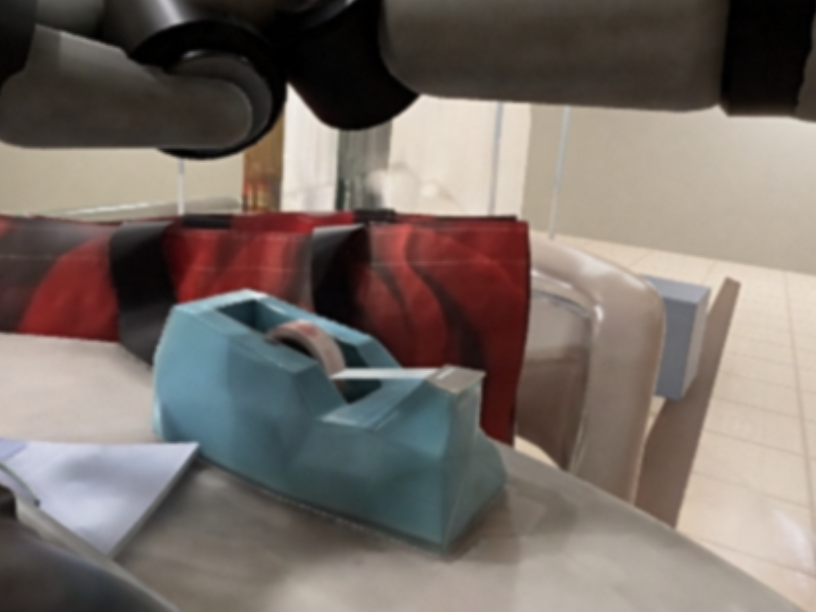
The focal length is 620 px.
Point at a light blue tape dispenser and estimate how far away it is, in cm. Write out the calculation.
Location: (252, 422)
Endpoints: (154, 355), (506, 480)
Apparent size = sqrt((506 - 154)^2 + (480 - 355)^2) = 374 px
True size ≈ 16.7 cm
Distance = focal length * true size / apparent size = 620 * 16.7 / 374 = 27.7 cm
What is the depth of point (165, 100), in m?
0.202
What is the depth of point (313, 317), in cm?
30.2
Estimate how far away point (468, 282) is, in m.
0.407
